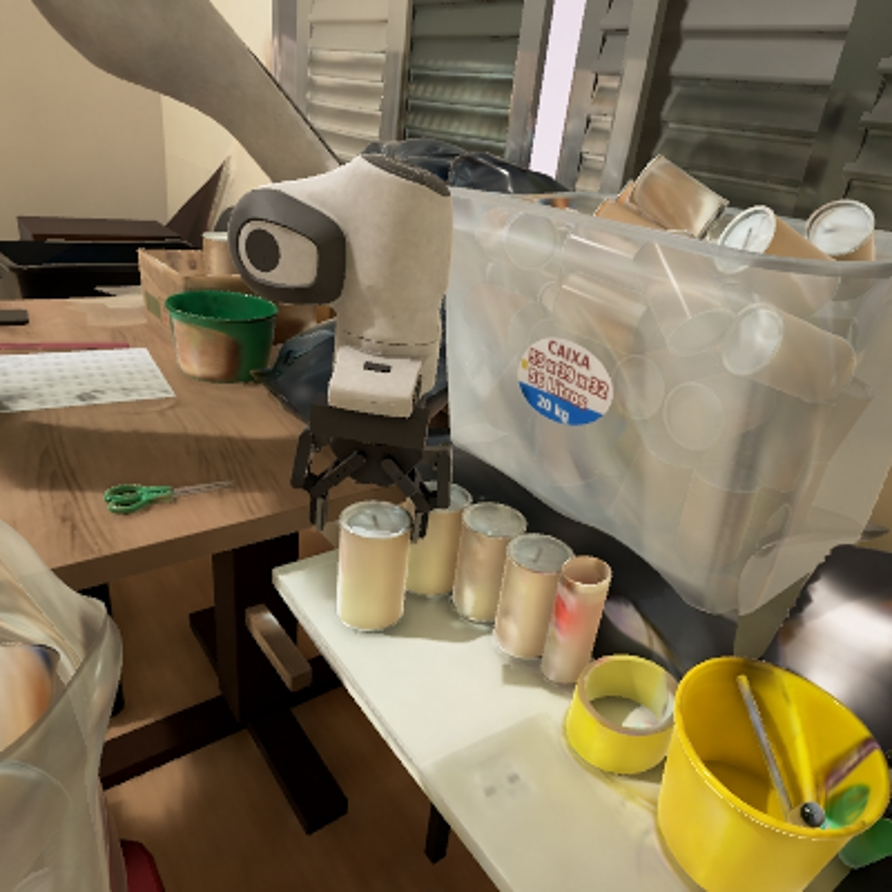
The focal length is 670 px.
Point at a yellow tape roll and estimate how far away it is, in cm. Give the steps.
Pixel: (607, 674)
Edges: (608, 771), (637, 656)
Size in pixels = sqrt((637 - 608)**2 + (771 - 656)**2) = 119 px
Real size ~ 10.5 cm
Depth = focal length * real size / size in pixels = 670 * 10.5 / 119 = 59.1 cm
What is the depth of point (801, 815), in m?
0.417
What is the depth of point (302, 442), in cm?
59.7
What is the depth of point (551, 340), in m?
0.680
